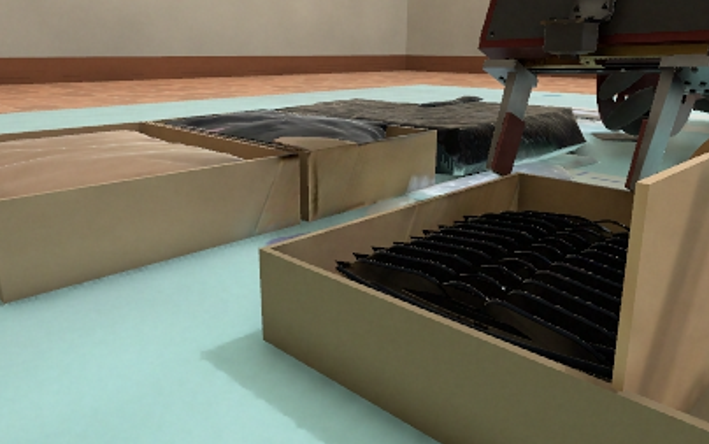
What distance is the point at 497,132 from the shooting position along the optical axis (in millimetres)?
389

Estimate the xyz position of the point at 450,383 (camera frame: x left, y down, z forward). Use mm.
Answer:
(-31, 53, 185)

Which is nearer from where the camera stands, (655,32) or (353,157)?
(655,32)

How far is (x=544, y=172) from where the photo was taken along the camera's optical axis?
22.57 inches

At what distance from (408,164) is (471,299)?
1.002 ft

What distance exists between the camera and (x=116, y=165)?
382mm

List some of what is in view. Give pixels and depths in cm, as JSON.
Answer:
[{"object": "cardboard box", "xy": [64, 220], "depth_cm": 30.9}]

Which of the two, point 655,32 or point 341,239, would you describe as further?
point 655,32

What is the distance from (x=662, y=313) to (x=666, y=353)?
0.019 metres

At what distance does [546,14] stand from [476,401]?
28.8cm

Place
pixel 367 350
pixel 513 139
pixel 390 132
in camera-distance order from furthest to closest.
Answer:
pixel 390 132
pixel 513 139
pixel 367 350

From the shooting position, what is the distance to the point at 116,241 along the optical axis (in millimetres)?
332

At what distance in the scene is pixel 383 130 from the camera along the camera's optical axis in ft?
1.832

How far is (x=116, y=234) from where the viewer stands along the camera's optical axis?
1.087 ft

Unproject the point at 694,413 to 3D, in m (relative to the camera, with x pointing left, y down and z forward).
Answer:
(-0.125, 0.071, 0.208)

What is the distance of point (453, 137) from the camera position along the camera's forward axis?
577 mm

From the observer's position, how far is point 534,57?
1.284ft
